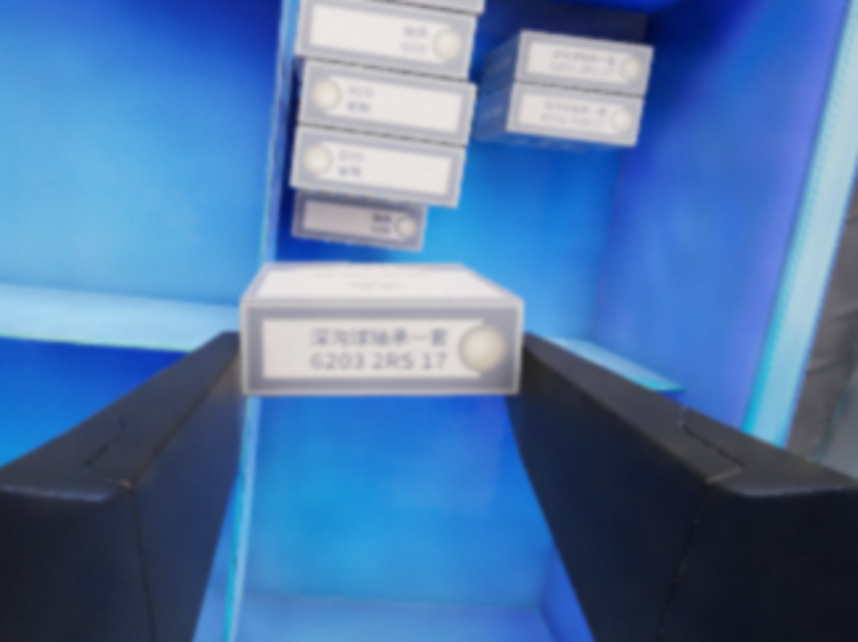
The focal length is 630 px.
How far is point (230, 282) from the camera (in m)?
0.261
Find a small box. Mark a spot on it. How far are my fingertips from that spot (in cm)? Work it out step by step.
Where the fingertips would meet: pixel (365, 362), depth ≈ 11.1 cm
Small box: pixel (282, 340), depth ≈ 9.9 cm
Forward = object depth − fingertip depth = 9.9 − 11.1 = -1.2 cm
Right of the fingertips ≈ -1.3 cm
Down from the fingertips ≈ -0.4 cm
Total distance = √(forward² + right² + down²) = √((-1.2)² + (-1.3)² + (-0.4)²) = 1.8 cm
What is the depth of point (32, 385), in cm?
26.5
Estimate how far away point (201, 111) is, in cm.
24.8
